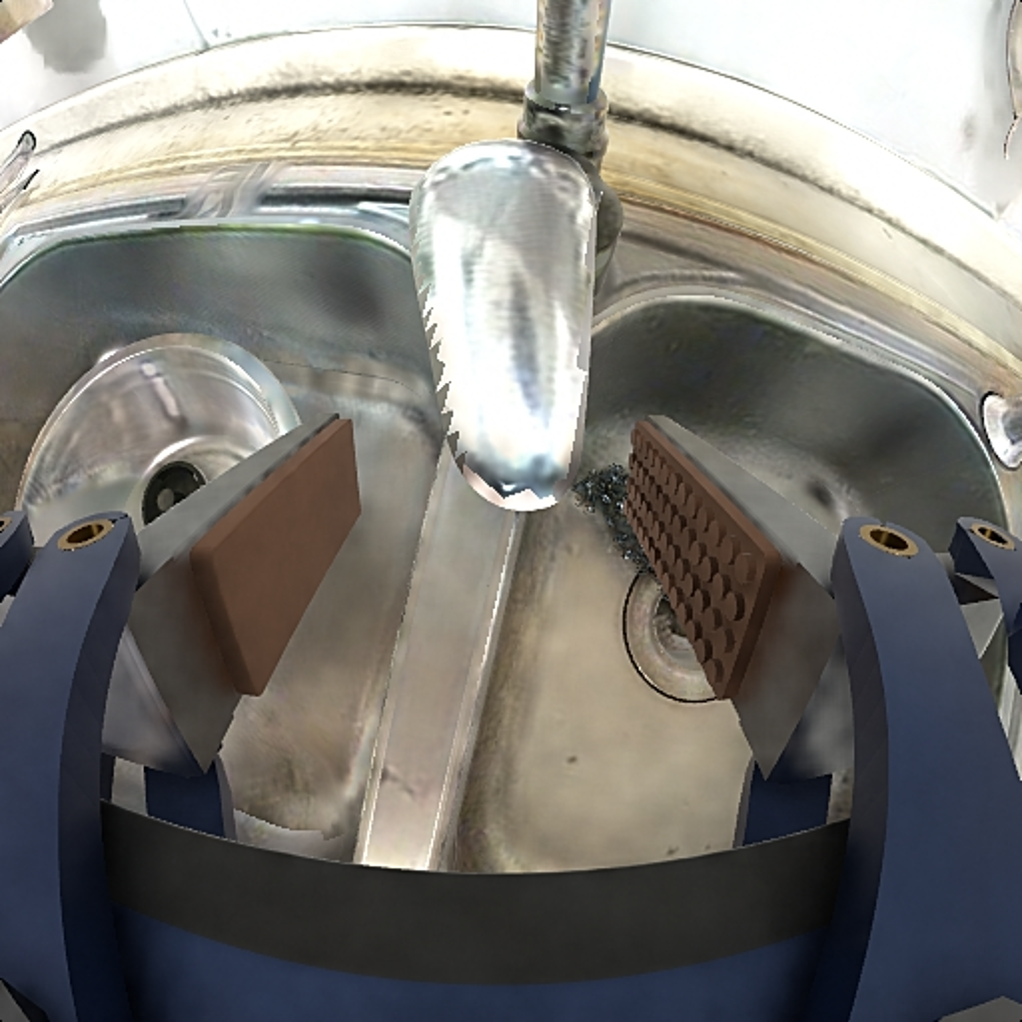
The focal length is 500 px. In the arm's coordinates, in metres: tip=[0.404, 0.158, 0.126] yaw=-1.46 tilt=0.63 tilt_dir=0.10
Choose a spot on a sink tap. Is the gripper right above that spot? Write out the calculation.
Sink tap: at (589, 138)
Where the gripper would land: (493, 525)
Gap right in the picture: about 0.027 m
Gap up in the picture: about 0.107 m
Picture right, in the arm's axes = (cos(yaw), sin(yaw)) = (cos(-1.46), sin(-1.46)) = (0.111, -0.994)
Picture up, in the arm's axes = (-sin(yaw), cos(yaw)) = (0.994, 0.111)
Move = gap right * picture right + gap up * picture up = 0.027 * (0.111, -0.994) + 0.107 * (0.994, 0.111) = (0.109, -0.015) m
New position = tip + move = (0.404, 0.158) + (0.109, -0.015) = (0.513, 0.143) m
Distance to move = sqrt(0.109^2 + (-0.015)^2) = 0.110 m
Lined up (within 0.02 m)? 0.110 >= 0.02, so no
